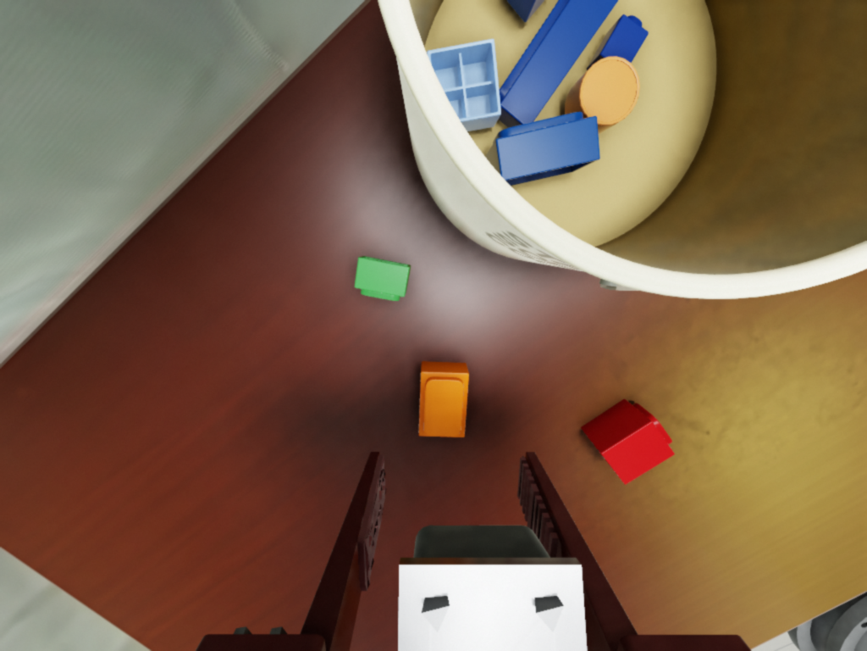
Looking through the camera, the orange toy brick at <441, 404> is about 21.7 centimeters away.
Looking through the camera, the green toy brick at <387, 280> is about 20.3 centimeters away.
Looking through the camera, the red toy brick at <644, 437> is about 21.5 centimeters away.
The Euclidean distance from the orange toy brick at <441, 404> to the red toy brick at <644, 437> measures 13.3 centimeters.
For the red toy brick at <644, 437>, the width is 4.3 centimeters.
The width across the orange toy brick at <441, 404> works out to 3.1 centimeters.
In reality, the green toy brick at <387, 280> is 3.2 centimeters wide.
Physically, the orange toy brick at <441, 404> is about 4.9 centimeters in length.
